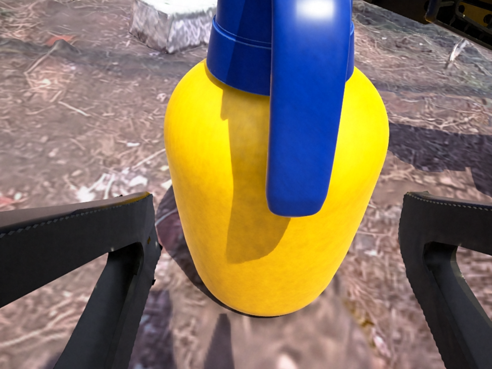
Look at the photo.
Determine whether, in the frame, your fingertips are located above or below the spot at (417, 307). Above
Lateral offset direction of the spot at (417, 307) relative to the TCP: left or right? right
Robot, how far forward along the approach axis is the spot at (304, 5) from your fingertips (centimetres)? 4.4
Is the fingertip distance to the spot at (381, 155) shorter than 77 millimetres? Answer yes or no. No
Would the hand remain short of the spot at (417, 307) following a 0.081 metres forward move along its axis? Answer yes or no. Yes
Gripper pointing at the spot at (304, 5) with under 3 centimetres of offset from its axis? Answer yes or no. No
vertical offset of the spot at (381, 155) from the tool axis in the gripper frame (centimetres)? 1.9 down
